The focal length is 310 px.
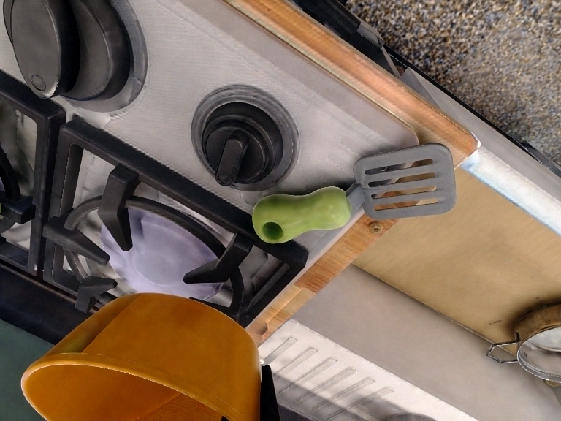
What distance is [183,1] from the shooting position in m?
0.115

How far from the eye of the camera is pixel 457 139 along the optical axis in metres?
0.134

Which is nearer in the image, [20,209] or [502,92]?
[20,209]

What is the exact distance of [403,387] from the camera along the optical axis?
0.245 meters

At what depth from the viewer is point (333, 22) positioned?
0.553 feet

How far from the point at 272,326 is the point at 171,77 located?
0.180 meters

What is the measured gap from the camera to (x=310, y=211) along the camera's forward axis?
133 mm

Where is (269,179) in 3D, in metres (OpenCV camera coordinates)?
(-0.005, -0.015, 0.147)

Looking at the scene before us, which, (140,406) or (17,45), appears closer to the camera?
(17,45)

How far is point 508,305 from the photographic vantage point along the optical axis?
0.990 ft

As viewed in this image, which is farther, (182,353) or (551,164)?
(551,164)

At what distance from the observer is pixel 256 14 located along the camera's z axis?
0.123 m

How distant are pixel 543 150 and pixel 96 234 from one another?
778 mm

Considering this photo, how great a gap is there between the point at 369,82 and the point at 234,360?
11.7cm

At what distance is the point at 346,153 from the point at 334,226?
1.27 inches

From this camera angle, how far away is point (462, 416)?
251 millimetres

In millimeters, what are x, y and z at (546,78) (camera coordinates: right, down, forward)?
(472, -234, 554)
